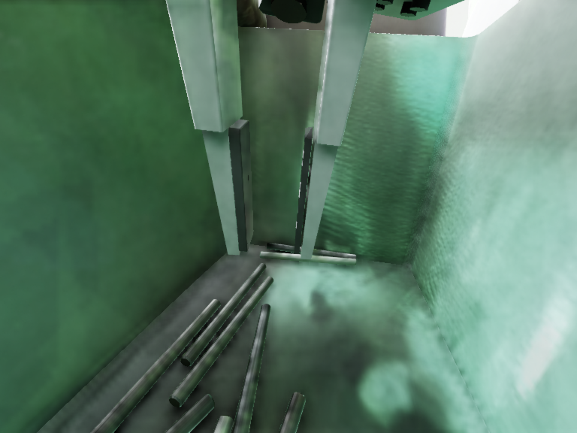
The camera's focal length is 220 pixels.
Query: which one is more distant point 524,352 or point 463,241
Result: Measured from the camera, the farther of point 524,352 and point 463,241 is point 463,241.
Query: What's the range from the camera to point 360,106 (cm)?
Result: The depth at point 360,106 is 17.6 cm.
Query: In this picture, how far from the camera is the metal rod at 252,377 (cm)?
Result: In this image, the depth of the metal rod at 252,377 is roughly 10.2 cm.
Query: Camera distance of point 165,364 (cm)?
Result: Point 165,364 is at a depth of 11.2 cm.
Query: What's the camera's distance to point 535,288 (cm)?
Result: Point 535,288 is at a depth of 7.0 cm.
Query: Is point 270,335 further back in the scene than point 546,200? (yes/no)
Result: yes
